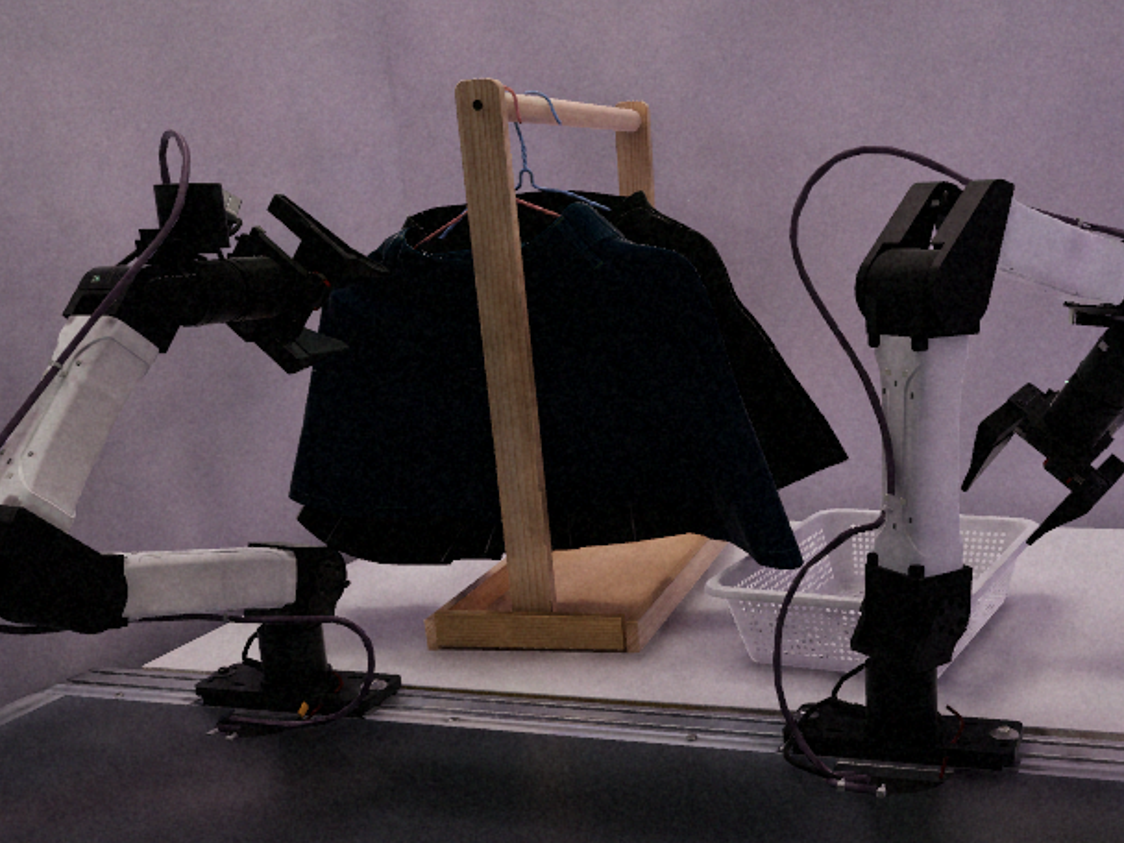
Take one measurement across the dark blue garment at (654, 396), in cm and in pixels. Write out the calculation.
Real size ≈ 21.6 cm
Endpoints: (540, 438), (731, 369)
Size in the image = sqrt((731 - 540)^2 + (438 - 369)^2) = 203 px
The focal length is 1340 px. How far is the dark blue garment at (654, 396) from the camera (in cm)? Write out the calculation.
Distance from the camera = focal length * real size / size in the image = 1340 * 21.6 / 203 = 142.6 cm
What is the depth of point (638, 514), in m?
1.425
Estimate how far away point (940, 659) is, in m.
1.100
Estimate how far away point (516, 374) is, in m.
1.358
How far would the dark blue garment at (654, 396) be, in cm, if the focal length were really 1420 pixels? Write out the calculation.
Distance from the camera = focal length * real size / size in the image = 1420 * 21.6 / 203 = 151.1 cm
